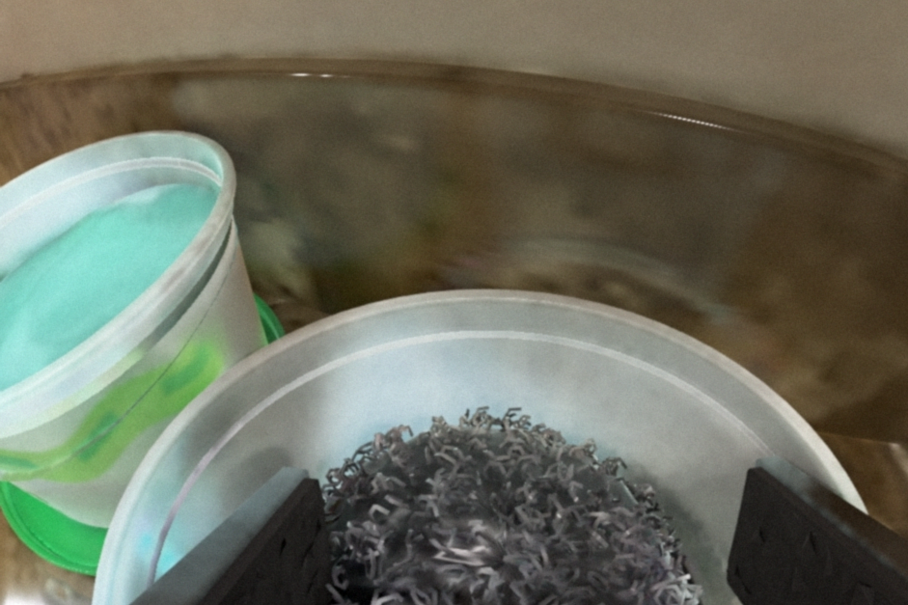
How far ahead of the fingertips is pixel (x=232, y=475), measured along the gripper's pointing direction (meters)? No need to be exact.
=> 0.01 m along the approach axis.
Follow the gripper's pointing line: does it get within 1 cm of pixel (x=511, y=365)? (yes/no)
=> No.
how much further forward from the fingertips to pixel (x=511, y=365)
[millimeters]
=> Estimated 37 mm.
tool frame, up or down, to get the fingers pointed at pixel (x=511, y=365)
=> It's up.
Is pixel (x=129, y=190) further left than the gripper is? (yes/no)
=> Yes.
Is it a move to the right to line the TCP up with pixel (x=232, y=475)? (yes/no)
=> No.
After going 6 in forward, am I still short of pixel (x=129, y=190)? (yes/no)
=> No.
